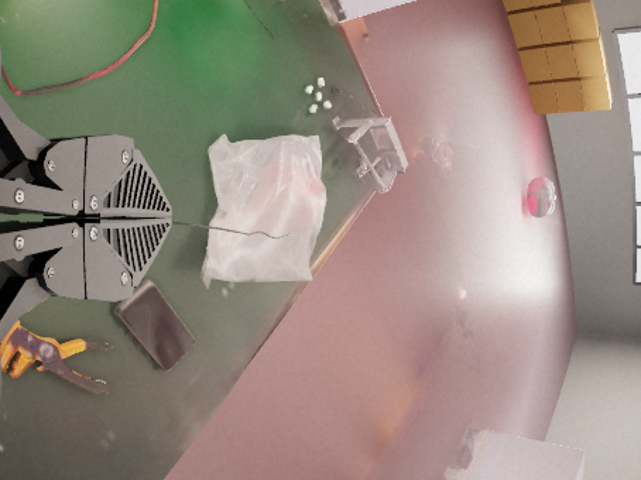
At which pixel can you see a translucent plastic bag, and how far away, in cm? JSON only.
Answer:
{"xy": [290, 201], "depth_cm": 78.7}

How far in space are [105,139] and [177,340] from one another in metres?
0.610

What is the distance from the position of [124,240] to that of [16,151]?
0.063 metres

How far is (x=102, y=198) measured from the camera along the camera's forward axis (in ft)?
0.459

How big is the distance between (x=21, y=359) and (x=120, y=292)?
19.39 inches

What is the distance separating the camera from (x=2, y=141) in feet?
0.318

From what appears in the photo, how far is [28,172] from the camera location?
0.353 feet

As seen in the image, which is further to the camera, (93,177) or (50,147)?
(93,177)

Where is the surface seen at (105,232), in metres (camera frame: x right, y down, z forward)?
(-0.073, -0.002, 0.145)

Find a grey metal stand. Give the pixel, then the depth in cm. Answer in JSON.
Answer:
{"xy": [388, 170], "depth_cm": 97.0}

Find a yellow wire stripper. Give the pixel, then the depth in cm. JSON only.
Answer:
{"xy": [17, 336], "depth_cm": 49.6}

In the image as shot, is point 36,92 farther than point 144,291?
No

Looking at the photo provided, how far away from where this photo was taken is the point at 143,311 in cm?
65.0

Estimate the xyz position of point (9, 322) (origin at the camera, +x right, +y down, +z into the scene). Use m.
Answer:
(-0.078, 0.022, 0.096)

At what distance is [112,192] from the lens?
0.147 meters

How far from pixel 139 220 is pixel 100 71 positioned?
0.529 metres

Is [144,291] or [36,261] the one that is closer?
[36,261]

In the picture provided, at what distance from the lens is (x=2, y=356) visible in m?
0.481

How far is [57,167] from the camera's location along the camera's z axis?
112mm

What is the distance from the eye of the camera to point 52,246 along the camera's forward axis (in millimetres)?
111
